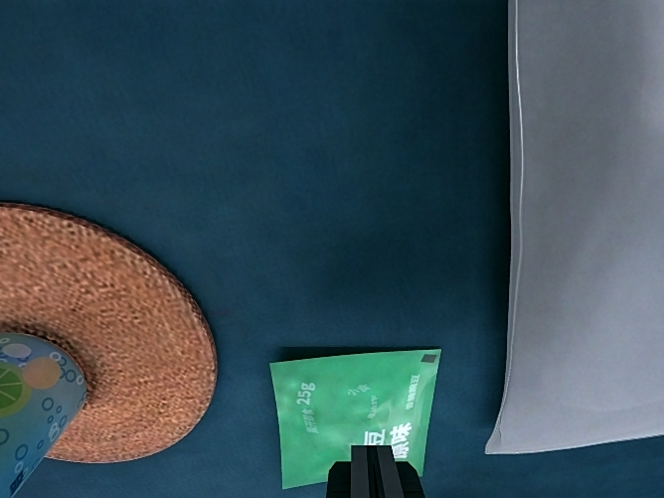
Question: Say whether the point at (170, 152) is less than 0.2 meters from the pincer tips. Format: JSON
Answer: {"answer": true}

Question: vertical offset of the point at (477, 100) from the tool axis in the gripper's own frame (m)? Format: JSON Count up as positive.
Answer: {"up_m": 0.130}

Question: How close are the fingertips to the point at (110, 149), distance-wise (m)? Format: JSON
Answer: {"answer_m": 0.156}

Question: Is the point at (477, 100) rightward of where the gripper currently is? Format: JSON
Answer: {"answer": true}

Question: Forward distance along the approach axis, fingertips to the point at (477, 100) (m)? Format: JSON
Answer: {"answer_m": 0.036}

